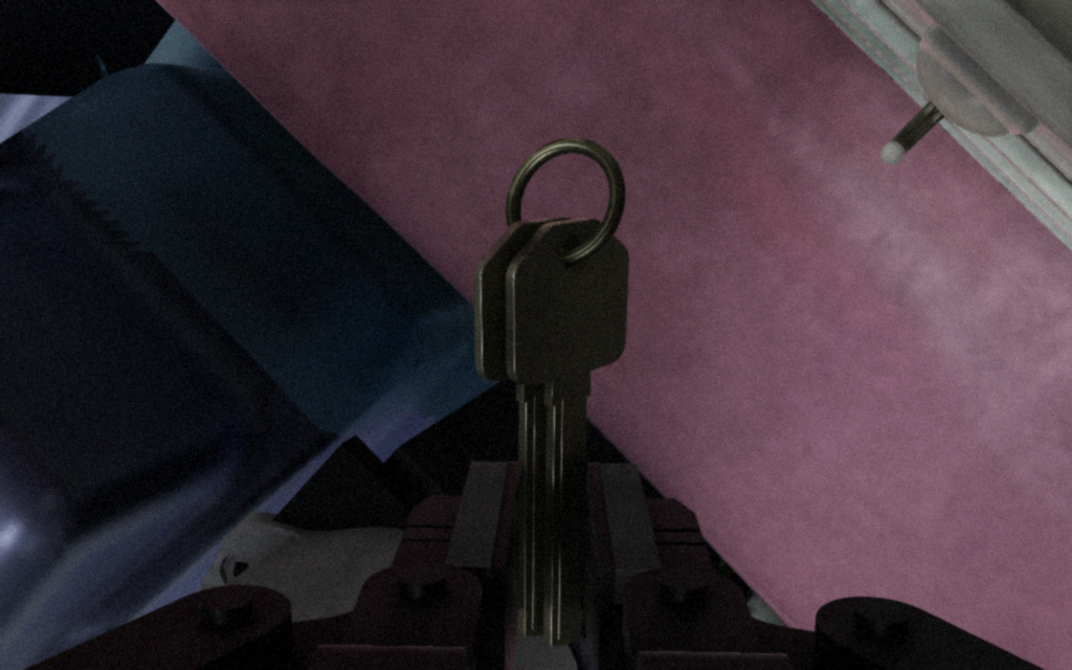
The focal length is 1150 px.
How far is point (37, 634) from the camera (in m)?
0.54
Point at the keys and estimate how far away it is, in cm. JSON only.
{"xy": [554, 290], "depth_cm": 14.5}
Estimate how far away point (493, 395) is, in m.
0.53
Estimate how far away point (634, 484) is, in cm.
14.7
